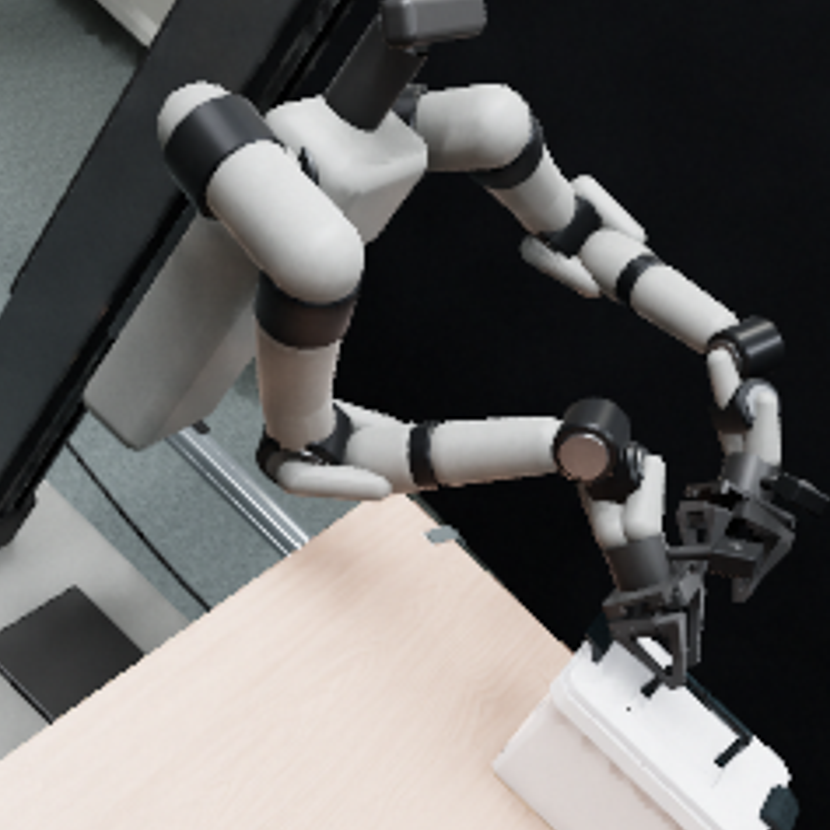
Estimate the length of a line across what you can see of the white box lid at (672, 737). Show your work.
Actual span ≈ 23.9 cm
Opposite edges: (579, 648), (766, 827)
Apparent span = √((766 − 579)² + (827 − 648)²) = 259 px
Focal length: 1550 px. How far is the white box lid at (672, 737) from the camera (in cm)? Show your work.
Depth = focal length × actual span / apparent span = 1550 × 23.9 / 259 = 143.0 cm
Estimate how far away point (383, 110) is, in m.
1.440
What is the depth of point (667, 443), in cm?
240.2
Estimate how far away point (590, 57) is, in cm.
225.7
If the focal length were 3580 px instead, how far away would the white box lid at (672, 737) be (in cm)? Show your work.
Depth = focal length × actual span / apparent span = 3580 × 23.9 / 259 = 330.4 cm
